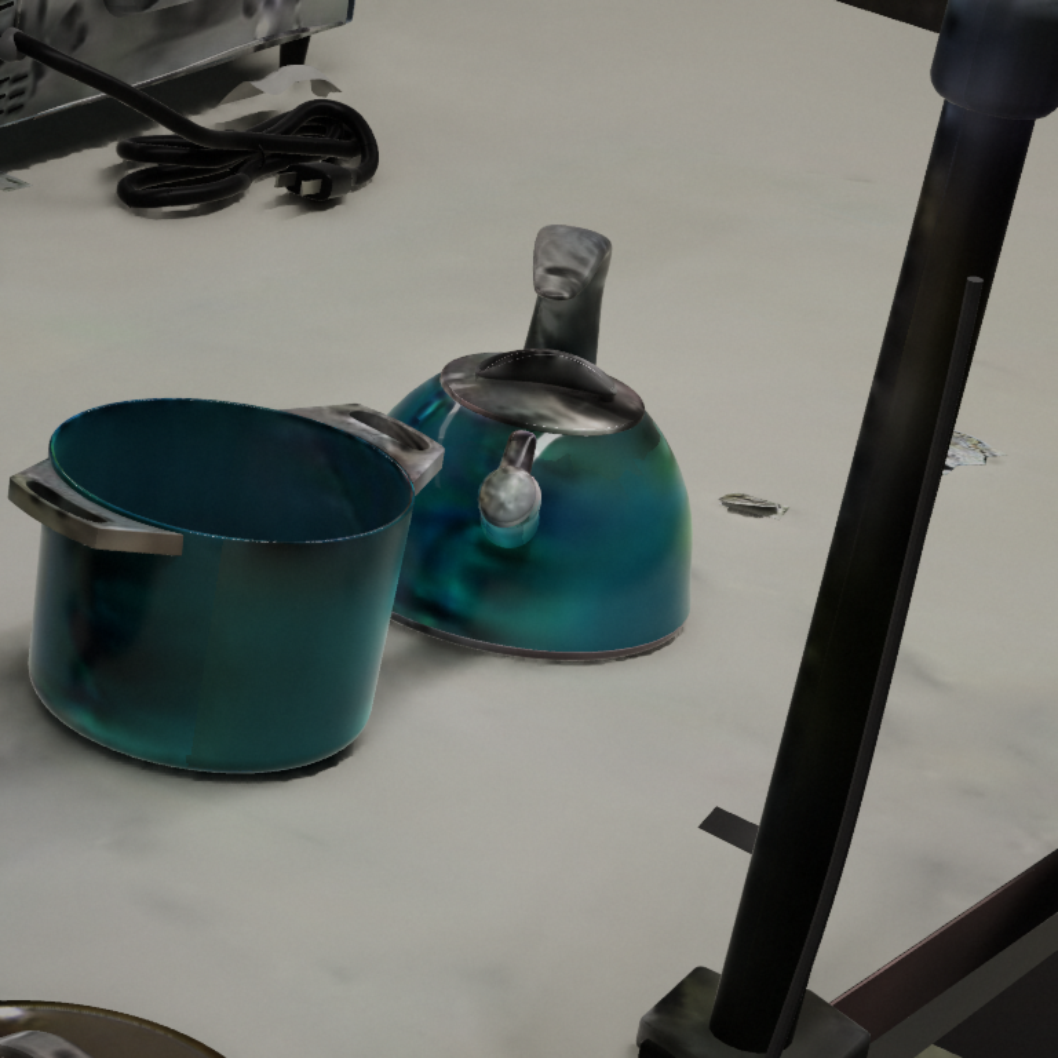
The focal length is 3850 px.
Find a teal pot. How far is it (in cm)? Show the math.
Position in the image: (269, 576)
Edges: (36, 579), (395, 591)
Size in pixels = sqrt((395 - 36)**2 + (591 - 579)**2) = 359 px
True size ~ 10.8 cm
Depth = focal length * true size / size in pixels = 3850 * 10.8 / 359 = 115.8 cm
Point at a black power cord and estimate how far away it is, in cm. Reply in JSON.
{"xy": [193, 139], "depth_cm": 164.5}
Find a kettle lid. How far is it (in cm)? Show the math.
Position in the image: (536, 382)
Edges: (440, 373), (644, 407)
Size in pixels = sqrt((644 - 440)**2 + (407 - 373)**2) = 207 px
True size ~ 7.0 cm
Depth = focal length * true size / size in pixels = 3850 * 7.0 / 207 = 130.2 cm
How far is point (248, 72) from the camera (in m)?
1.865
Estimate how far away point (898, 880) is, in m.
1.173
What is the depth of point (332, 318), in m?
1.557
